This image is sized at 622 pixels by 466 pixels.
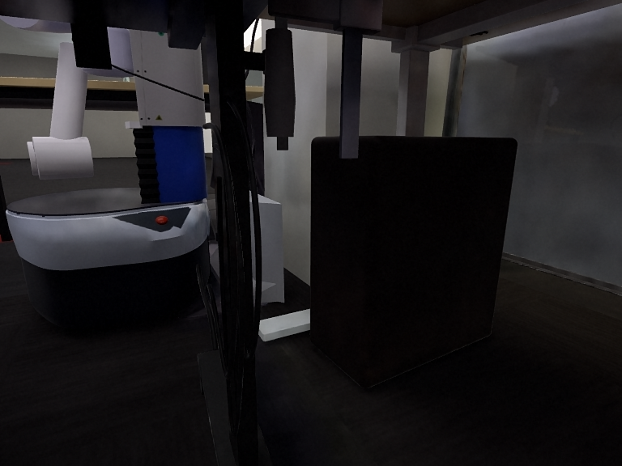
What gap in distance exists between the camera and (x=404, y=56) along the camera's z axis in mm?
1000

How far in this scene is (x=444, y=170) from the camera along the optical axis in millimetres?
764

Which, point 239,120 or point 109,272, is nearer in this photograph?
point 239,120

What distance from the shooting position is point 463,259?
86.6 centimetres

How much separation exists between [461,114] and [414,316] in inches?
30.19

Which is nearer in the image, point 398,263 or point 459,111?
point 398,263

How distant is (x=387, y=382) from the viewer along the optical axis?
0.82m

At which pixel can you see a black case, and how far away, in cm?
[420, 207], 75.1 cm

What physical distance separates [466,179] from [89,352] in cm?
101.2

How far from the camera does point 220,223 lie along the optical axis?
0.41m

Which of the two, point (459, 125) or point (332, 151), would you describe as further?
point (459, 125)

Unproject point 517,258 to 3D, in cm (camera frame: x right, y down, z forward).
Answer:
(61.5, 7.6, 108.5)

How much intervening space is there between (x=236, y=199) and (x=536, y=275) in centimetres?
149.2

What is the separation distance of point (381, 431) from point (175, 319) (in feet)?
2.29

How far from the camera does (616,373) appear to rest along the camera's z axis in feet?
2.82

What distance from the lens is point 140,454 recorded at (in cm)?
63.1

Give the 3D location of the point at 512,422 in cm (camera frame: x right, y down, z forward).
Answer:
(38.9, 36.7, 70.6)

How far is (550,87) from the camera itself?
977mm
